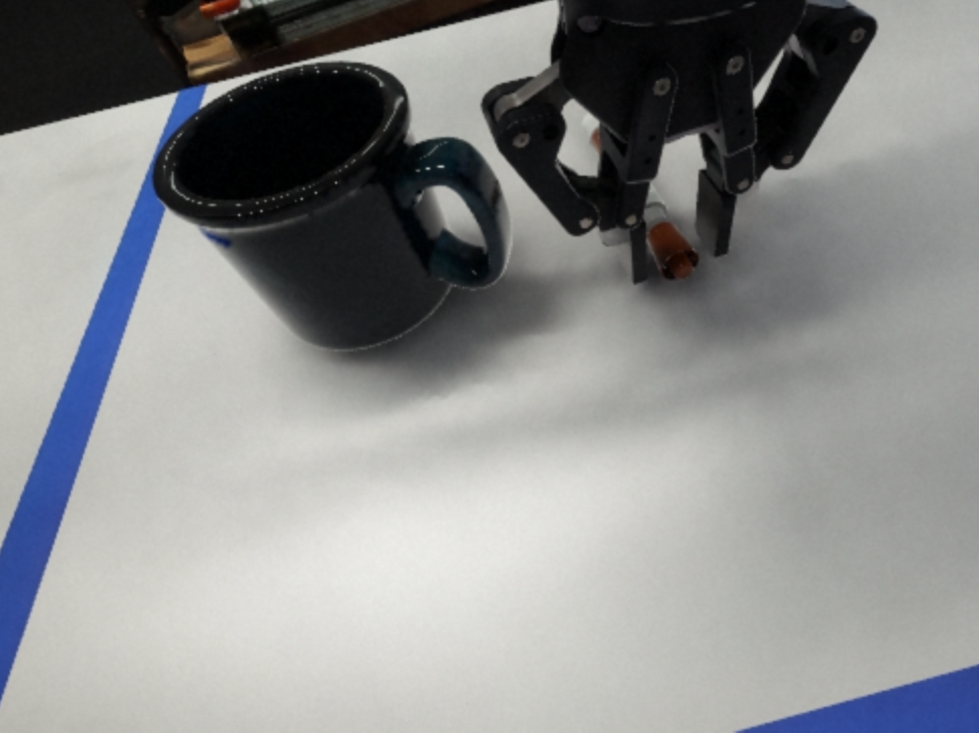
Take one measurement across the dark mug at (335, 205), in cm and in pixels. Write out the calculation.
Actual size ~ 9.4 cm
Edge pixels: (252, 289), (412, 129)
Size in pixels = sqrt((412 - 252)**2 + (289 - 129)**2) = 226 px
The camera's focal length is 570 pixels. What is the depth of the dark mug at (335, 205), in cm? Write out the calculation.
Depth = focal length * actual size / size in pixels = 570 * 9.4 / 226 = 23.7 cm
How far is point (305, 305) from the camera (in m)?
0.242
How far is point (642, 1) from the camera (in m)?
0.147
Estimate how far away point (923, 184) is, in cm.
29.0
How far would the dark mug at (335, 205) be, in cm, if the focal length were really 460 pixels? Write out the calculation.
Depth = focal length * actual size / size in pixels = 460 * 9.4 / 226 = 19.1 cm
